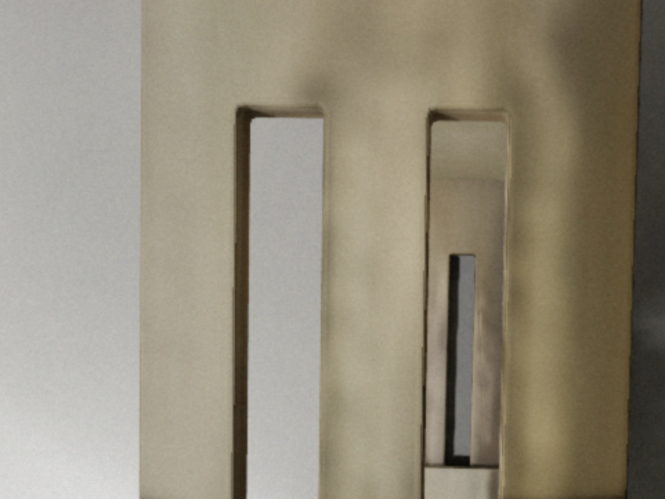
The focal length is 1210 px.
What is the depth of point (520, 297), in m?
0.13
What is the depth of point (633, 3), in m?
0.13
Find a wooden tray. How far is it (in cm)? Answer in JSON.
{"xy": [438, 8], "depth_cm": 13.0}
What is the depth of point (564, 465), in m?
0.13
